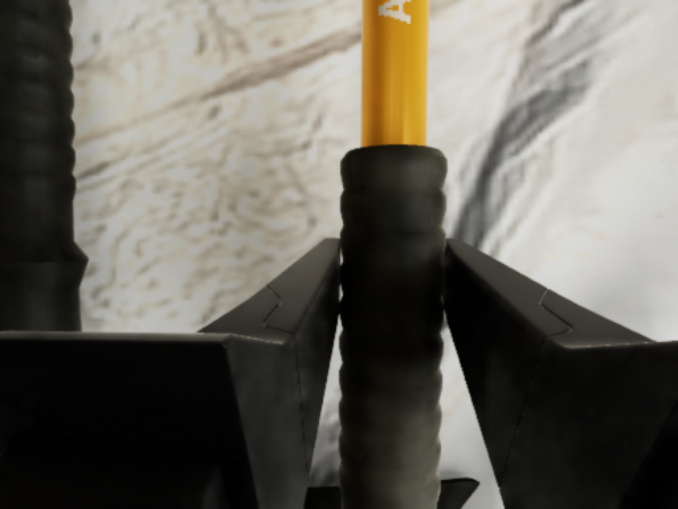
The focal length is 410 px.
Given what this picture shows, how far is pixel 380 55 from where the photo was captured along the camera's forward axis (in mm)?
95

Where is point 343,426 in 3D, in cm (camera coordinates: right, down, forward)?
(0.1, 4.3, 10.3)

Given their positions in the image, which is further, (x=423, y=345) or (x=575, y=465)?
(x=423, y=345)

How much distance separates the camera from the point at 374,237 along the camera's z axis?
0.09 m

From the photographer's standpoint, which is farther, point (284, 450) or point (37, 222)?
point (37, 222)

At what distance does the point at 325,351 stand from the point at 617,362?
0.179ft

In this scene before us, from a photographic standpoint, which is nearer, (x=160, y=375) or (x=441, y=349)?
(x=160, y=375)

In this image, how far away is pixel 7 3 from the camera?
115mm

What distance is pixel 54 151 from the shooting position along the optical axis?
0.12 m

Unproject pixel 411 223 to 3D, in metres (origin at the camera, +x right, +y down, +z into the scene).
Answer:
(0.016, -0.007, 0.092)

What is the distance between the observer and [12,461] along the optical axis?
43 millimetres

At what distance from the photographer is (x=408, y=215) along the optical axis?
0.09 m

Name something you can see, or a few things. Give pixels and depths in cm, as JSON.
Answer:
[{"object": "orange trekking pole", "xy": [375, 329], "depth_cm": 9.4}]

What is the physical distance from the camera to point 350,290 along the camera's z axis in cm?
9.8

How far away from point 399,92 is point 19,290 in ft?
0.39

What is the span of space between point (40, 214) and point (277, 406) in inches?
4.31

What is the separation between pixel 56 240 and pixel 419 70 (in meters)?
0.12

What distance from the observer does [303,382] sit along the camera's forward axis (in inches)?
2.73
